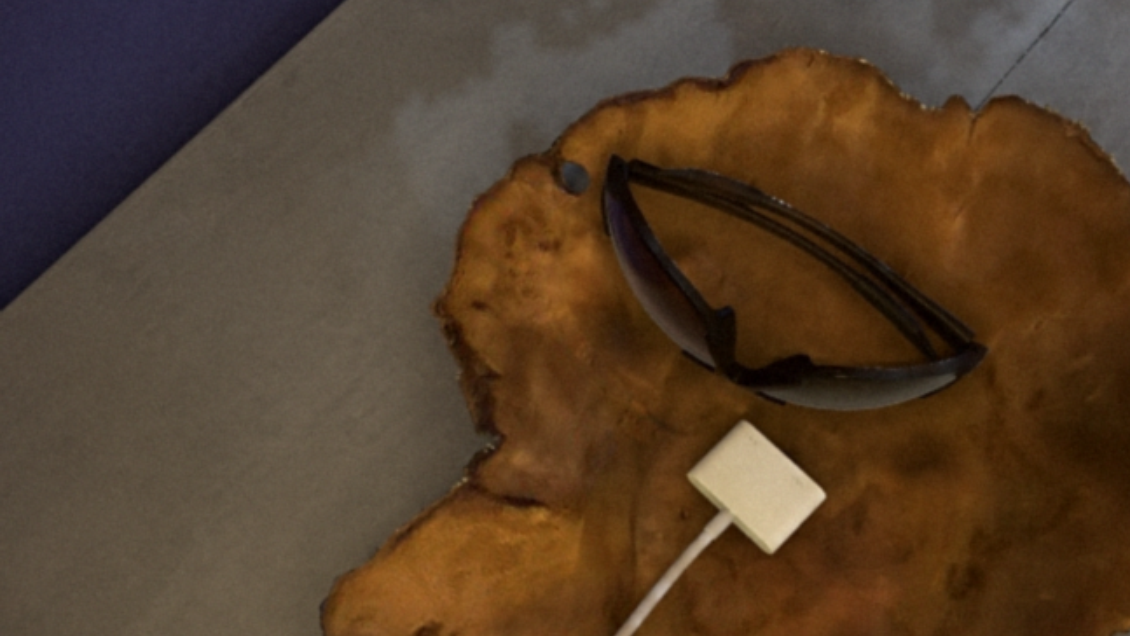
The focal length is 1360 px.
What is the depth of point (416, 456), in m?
0.461
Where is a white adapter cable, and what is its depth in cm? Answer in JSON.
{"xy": [758, 477], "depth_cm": 43.5}
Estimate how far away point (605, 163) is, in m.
0.447
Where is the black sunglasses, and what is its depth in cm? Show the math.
Pixel: (689, 313)
Endpoints: (600, 210), (942, 390)
Apparent size = √((942 − 600)² + (390 − 210)²) = 386 px
True size ≈ 12.2 cm
Depth = focal length × true size ÷ apparent size = 1360 × 12.2 ÷ 386 = 43.0 cm
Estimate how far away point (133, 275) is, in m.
0.493
